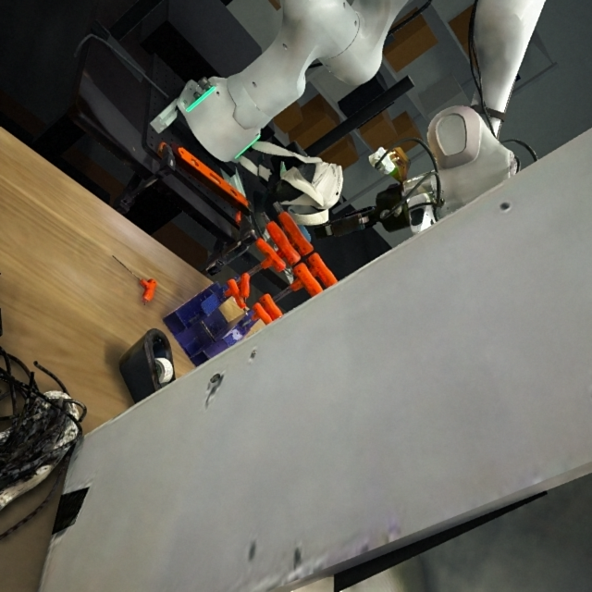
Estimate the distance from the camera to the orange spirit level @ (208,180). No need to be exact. 130 cm
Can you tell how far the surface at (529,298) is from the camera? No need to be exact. 51 cm
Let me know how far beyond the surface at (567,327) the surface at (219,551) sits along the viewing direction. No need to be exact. 9 cm
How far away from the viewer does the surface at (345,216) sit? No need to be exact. 114 cm
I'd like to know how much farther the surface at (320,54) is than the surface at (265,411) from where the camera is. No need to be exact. 59 cm
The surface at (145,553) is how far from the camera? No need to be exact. 62 cm
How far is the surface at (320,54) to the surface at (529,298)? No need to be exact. 86 cm
